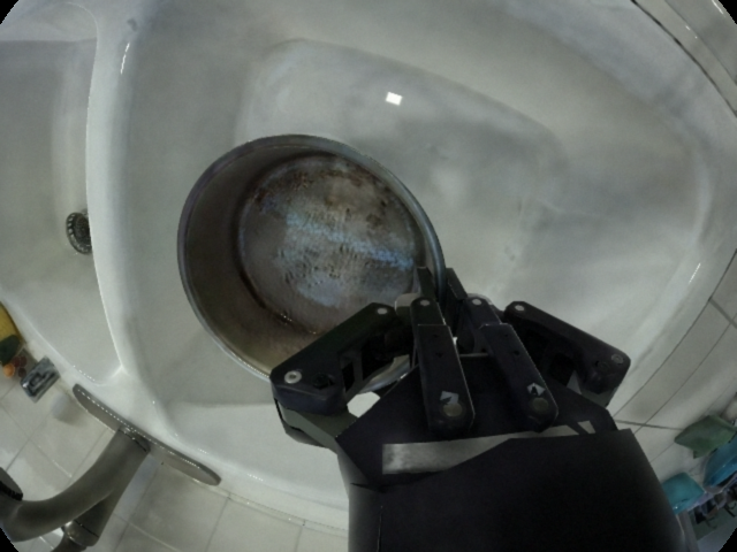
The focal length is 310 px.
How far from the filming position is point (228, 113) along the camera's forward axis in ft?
0.813

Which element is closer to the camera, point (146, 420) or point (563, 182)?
point (563, 182)

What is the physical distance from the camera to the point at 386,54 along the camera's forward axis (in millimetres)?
213

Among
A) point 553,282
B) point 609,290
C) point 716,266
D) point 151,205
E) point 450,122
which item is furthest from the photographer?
point 450,122

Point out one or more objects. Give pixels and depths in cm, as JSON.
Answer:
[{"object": "faucet", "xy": [105, 495], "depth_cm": 18.8}]

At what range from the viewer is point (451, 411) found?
6.9cm

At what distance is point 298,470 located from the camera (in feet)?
0.978

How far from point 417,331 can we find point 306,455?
0.305m

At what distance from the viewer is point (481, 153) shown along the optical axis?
273 mm

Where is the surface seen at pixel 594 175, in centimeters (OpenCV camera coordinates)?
(18.9, -8.4, 19.9)

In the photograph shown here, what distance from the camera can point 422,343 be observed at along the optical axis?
9.5 cm

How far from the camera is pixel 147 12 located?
0.331ft

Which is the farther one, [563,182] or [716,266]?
[563,182]

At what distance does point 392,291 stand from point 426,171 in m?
0.144

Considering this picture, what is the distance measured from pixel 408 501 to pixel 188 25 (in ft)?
0.864

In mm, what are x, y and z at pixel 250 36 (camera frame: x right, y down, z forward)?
(-100, -203, 191)

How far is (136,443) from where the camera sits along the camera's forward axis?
270 millimetres

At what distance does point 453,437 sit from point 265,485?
0.320 meters
